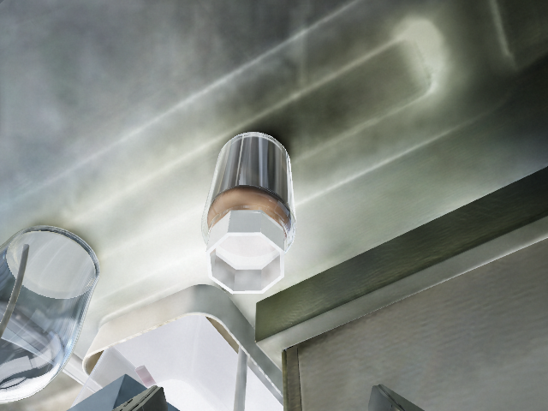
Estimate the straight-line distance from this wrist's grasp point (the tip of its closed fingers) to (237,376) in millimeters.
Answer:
157

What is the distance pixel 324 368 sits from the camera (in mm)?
233

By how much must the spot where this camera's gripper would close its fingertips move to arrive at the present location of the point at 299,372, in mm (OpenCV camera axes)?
(17, 48, 123)

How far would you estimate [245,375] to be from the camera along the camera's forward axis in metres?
0.263

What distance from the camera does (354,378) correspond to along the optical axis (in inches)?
8.59

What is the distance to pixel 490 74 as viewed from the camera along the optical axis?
207 mm

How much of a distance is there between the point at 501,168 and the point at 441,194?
0.035 metres

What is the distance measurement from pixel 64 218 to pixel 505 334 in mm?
248

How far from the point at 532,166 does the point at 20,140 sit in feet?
0.938

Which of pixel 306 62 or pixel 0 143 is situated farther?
pixel 0 143

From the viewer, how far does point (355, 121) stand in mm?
219

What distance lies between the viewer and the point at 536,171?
23.5 cm

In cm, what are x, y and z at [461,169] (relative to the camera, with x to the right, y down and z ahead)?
(10.7, -2.0, 23.4)

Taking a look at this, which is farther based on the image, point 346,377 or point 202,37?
point 346,377

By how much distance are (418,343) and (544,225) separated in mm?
90

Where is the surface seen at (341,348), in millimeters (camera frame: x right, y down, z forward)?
(39, 83, 238)

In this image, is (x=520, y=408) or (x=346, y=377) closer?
(x=520, y=408)

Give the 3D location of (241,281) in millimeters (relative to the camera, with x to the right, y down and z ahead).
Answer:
(-13, 31, 166)

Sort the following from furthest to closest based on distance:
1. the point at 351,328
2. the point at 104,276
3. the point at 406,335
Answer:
the point at 104,276 > the point at 351,328 > the point at 406,335

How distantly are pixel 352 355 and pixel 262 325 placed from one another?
6.1 centimetres

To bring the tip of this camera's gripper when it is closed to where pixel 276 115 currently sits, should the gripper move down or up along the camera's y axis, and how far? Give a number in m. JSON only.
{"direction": "up", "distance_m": 0.098}

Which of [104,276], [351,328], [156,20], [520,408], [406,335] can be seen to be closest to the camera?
[520,408]

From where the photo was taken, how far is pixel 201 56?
7.94 inches

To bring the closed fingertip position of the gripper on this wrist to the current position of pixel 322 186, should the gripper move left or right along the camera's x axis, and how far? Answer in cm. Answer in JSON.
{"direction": "right", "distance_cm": 3.0}

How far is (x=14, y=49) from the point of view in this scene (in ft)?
0.655

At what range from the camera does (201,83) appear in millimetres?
209

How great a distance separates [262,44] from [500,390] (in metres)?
0.190
